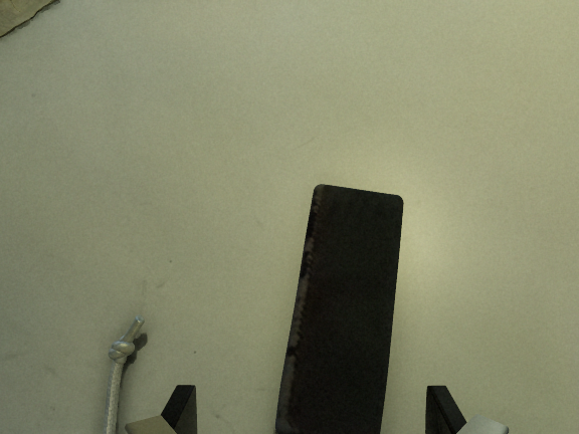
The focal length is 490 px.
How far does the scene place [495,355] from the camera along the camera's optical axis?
25.3cm

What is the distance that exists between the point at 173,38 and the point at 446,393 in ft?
0.939

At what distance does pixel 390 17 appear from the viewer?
33.8 cm

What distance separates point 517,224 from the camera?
278 mm

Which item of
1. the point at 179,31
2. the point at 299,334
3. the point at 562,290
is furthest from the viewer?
the point at 179,31

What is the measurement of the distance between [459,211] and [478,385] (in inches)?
3.79

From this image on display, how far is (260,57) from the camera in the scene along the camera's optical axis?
33.2 cm

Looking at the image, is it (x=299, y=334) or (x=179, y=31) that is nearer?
(x=299, y=334)

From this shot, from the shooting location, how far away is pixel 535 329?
25.6 cm

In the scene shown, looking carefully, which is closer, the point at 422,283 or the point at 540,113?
the point at 422,283

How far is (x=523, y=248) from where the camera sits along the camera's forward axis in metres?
0.272

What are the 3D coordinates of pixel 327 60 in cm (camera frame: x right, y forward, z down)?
(2.5, 32.8, -10.5)

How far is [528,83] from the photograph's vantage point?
312mm

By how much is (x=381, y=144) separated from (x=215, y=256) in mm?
122

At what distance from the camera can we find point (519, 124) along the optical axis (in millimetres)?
302

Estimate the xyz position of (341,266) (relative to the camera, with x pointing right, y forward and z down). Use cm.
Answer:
(2.6, 24.5, 2.5)

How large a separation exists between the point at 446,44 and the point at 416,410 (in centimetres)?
23.3
